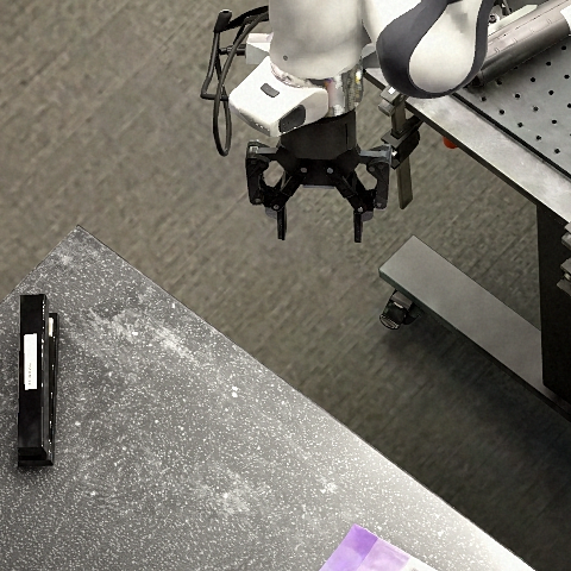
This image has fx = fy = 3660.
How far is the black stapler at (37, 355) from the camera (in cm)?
363.9
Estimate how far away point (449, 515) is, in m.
3.56
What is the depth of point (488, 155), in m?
3.87
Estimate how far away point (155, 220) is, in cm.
473.0
